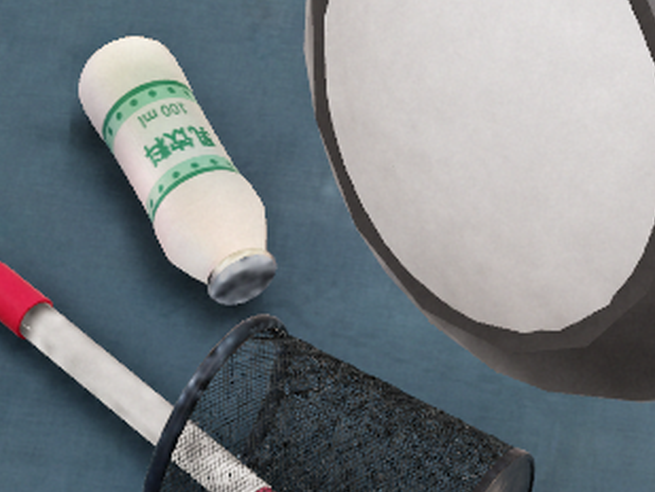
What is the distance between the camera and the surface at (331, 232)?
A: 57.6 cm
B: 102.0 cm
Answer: B: 102.0 cm
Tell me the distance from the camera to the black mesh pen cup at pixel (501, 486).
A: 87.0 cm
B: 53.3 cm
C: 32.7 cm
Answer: A: 87.0 cm
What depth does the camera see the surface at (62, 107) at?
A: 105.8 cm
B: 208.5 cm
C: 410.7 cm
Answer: A: 105.8 cm
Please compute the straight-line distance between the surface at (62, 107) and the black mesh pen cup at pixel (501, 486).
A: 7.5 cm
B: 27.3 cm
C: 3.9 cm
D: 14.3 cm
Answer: B: 27.3 cm
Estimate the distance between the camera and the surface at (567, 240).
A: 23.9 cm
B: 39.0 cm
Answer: B: 39.0 cm
